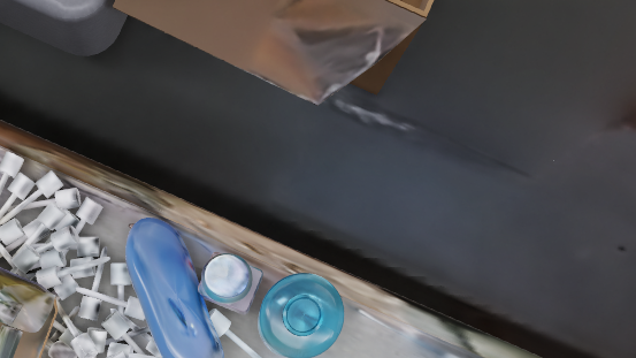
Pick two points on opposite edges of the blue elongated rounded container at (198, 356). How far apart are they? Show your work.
Real size ≈ 5.8 cm
Opposite edges: (144, 315), (201, 295)
Size in pixels = √((201 − 144)² + (315 − 295)²) = 60 px
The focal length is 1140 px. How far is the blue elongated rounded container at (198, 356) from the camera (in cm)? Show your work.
Depth = focal length × real size / size in pixels = 1140 × 5.8 / 60 = 110.2 cm
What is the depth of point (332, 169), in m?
1.859
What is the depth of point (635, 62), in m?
1.899
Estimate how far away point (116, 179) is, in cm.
113.8
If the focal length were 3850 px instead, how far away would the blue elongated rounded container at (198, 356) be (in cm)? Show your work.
Depth = focal length × real size / size in pixels = 3850 × 5.8 / 60 = 372.2 cm
